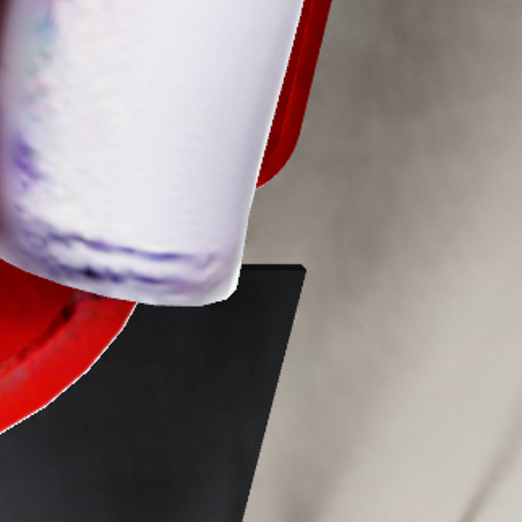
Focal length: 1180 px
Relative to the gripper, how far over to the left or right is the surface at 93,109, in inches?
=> 3 inches left.
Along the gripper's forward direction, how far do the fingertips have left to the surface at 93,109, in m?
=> 0.11 metres.
